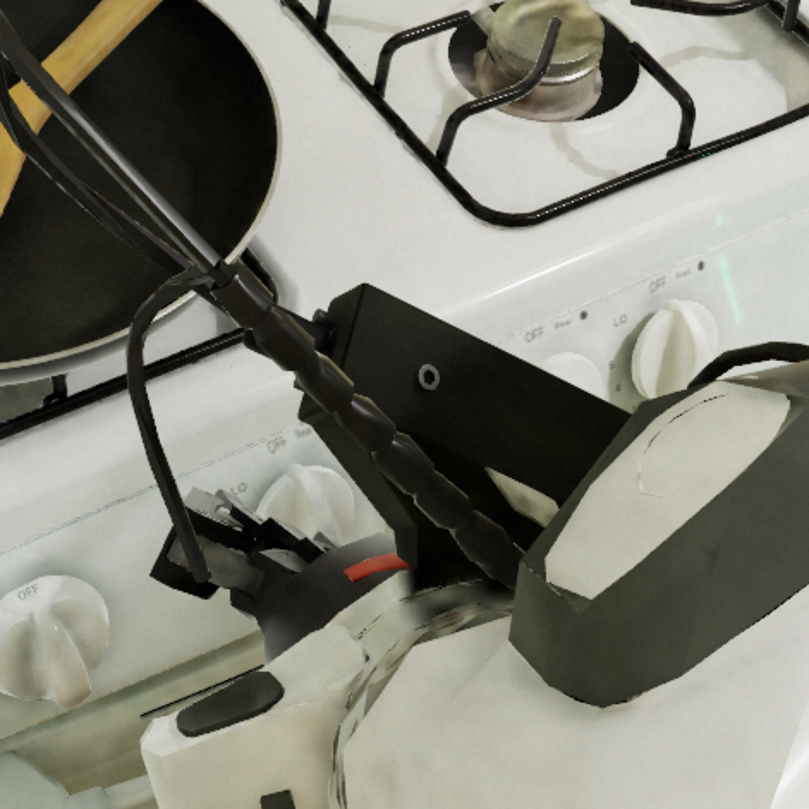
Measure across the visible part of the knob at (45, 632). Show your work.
Real size ≈ 5.7 cm
Opposite edges: (23, 699), (64, 575)
Apparent size = √((64 − 23)² + (699 − 575)²) = 131 px
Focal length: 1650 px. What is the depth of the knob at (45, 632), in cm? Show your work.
Distance from the camera = focal length × real size / apparent size = 1650 × 5.7 / 131 = 71.8 cm
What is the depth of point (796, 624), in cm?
34.6
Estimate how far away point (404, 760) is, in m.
0.410
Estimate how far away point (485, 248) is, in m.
0.767
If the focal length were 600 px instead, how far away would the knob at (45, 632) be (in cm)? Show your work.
Distance from the camera = focal length × real size / apparent size = 600 × 5.7 / 131 = 26.1 cm
